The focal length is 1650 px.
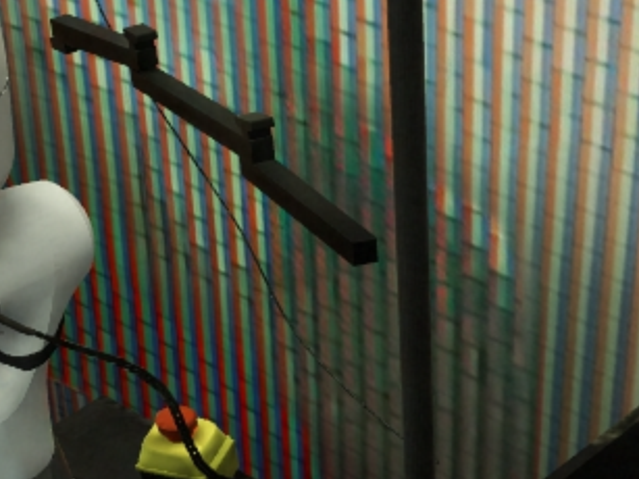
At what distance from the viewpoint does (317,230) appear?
1.608 m

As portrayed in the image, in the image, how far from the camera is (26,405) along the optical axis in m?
1.457

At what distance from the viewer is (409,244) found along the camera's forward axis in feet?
4.817

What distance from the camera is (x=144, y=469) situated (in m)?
1.738

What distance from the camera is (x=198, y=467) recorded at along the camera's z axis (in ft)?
5.392

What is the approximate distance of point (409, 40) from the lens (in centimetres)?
137.3

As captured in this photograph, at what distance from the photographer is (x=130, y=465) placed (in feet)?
5.962

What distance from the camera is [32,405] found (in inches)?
57.67

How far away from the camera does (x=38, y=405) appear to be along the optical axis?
1475mm
